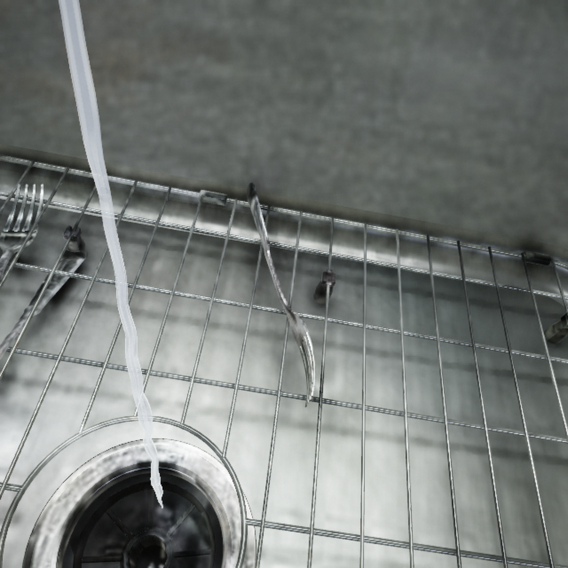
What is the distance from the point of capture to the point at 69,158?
1.236ft

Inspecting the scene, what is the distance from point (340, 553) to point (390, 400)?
10.3 cm

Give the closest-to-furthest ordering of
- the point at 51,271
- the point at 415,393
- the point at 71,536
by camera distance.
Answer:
the point at 71,536
the point at 51,271
the point at 415,393

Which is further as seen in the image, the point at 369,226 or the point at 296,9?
the point at 369,226

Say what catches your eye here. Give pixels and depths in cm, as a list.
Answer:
- sink grid [319,297]: 36.1 cm
- steel fork [298,325]: 30.9 cm

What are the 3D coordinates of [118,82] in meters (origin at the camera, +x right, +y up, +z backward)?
(-0.113, 0.138, -0.326)

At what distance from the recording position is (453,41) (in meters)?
0.288

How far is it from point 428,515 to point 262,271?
20.3cm

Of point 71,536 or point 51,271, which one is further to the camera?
point 51,271

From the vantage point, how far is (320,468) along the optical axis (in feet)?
0.982

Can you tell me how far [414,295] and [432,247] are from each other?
5.1cm

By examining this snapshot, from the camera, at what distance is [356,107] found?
325 millimetres

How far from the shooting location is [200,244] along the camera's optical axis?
380mm

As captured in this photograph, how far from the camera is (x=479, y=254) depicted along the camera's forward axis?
1.337ft

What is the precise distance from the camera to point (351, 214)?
39.4 centimetres

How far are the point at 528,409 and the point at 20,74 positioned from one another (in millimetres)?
427

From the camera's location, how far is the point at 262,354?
13.25 inches

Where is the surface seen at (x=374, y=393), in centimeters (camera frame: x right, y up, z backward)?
(6.4, -7.7, -33.3)
